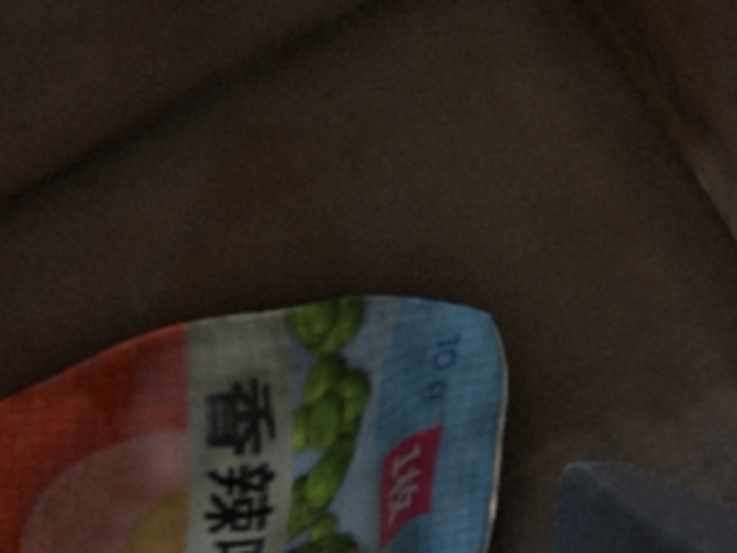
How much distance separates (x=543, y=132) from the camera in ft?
0.482

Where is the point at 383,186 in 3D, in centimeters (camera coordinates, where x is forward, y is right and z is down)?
(14.3, 0.1, -0.8)

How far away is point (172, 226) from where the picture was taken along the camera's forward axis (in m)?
0.137

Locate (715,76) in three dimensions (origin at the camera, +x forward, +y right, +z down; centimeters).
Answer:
(14.0, 3.0, -1.8)

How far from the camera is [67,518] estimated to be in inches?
4.70

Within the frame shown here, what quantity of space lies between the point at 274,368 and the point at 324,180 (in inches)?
1.11

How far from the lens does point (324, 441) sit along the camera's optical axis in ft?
0.397

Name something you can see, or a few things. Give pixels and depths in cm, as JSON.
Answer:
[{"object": "egg snack pack", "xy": [174, 472], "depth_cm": 11.6}]

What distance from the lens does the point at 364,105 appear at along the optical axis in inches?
5.61

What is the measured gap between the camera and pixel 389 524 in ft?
0.425

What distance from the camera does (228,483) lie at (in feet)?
0.383

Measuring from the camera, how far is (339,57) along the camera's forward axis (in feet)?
0.467
